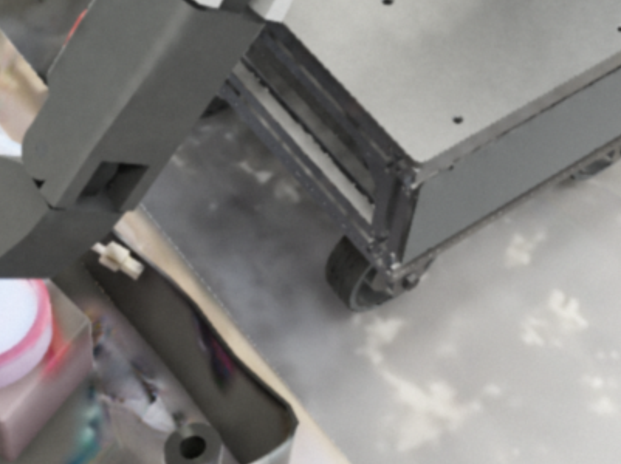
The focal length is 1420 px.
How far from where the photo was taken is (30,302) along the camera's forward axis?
73.0cm

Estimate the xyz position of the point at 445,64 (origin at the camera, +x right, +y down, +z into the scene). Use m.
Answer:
(0.119, -0.149, 1.261)

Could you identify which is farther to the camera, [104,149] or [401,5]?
[401,5]

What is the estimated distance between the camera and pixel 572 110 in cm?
131.0

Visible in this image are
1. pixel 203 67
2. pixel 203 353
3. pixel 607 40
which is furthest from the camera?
pixel 607 40

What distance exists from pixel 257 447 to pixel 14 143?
0.250 metres

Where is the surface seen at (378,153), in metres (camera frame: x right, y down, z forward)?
(0.059, -0.068, 1.242)

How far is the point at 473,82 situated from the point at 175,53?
0.814m

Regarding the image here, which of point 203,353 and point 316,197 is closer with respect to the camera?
point 203,353

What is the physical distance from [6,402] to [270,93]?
738 millimetres

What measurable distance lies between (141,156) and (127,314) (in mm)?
329

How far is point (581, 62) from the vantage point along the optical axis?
1.276m

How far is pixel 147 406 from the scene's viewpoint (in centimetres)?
78.3

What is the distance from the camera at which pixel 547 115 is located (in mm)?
1281

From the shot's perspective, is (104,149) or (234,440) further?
(234,440)

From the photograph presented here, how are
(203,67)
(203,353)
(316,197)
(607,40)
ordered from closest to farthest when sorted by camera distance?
(203,67) < (203,353) < (607,40) < (316,197)

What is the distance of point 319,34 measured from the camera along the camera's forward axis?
1268 mm

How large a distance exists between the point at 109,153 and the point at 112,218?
39 mm

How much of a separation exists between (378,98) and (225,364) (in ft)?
1.776

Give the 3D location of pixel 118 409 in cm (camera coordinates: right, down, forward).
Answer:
(-10.6, 9.8, 78.1)

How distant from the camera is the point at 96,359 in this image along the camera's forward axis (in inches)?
31.46

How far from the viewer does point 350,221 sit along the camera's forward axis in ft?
4.432

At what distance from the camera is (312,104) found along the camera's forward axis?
145.1 centimetres
